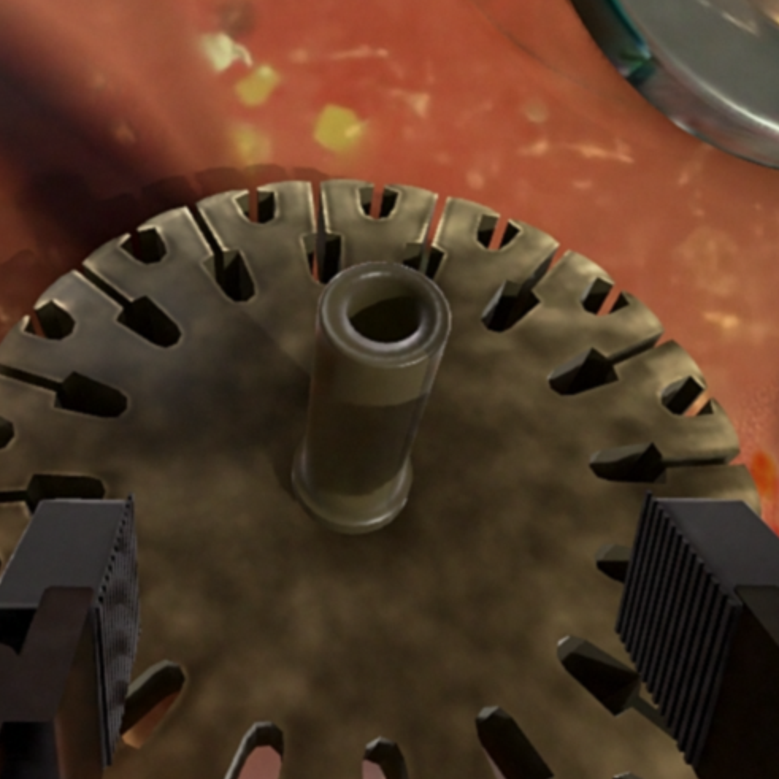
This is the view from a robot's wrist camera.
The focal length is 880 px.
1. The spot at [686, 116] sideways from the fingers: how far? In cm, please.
Right by 9.6 cm.
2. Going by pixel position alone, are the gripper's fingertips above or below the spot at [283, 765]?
Above.
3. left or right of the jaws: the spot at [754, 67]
Right.
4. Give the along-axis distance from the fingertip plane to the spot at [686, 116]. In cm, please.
About 16.3 cm.
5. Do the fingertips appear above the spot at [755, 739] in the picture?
Yes.
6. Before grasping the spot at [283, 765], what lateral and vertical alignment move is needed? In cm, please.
Left by 1.0 cm; down by 4.4 cm.
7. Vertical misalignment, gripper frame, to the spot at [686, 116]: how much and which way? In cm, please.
Up by 2.3 cm.
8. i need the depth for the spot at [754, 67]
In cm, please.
About 22.3 cm.
